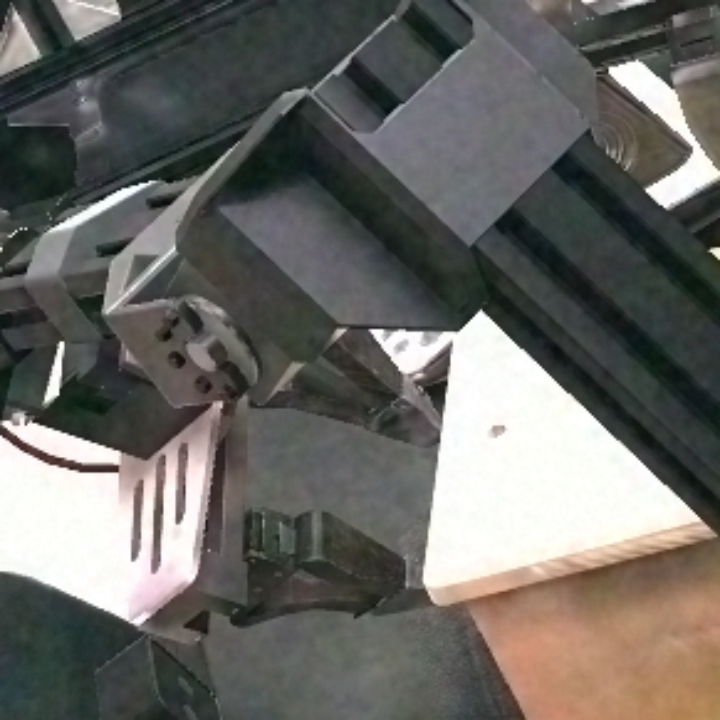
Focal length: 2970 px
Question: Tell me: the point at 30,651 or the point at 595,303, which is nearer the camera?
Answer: Looks like the point at 595,303.

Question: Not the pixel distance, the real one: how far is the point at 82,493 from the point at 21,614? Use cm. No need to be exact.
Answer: The distance is about 110 cm.

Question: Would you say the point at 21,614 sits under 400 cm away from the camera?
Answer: yes

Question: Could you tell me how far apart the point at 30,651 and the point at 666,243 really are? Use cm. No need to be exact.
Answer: Best guess: 102 cm.

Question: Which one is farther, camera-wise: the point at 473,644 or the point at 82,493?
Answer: The point at 82,493.

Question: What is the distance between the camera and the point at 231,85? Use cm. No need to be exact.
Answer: I'd estimate 157 cm.

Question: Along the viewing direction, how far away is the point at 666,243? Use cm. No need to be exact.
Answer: Its depth is about 64 cm.

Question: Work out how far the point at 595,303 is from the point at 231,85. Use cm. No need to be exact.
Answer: Close to 95 cm.

